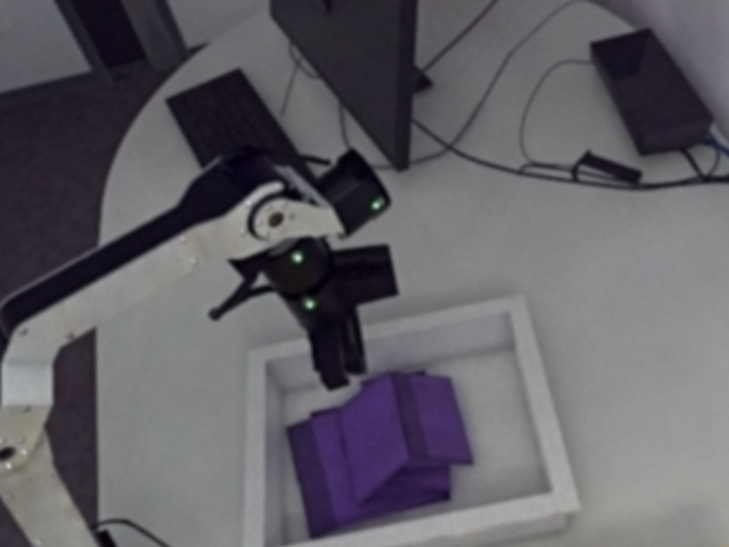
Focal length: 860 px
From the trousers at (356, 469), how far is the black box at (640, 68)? 2.5 ft.
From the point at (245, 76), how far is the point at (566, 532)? 3.3 ft.
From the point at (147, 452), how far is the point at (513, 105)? 2.5 ft.
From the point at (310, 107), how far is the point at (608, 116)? 1.7 ft.
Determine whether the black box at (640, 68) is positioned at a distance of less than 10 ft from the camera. Yes.
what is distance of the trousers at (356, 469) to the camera 3.3 ft.
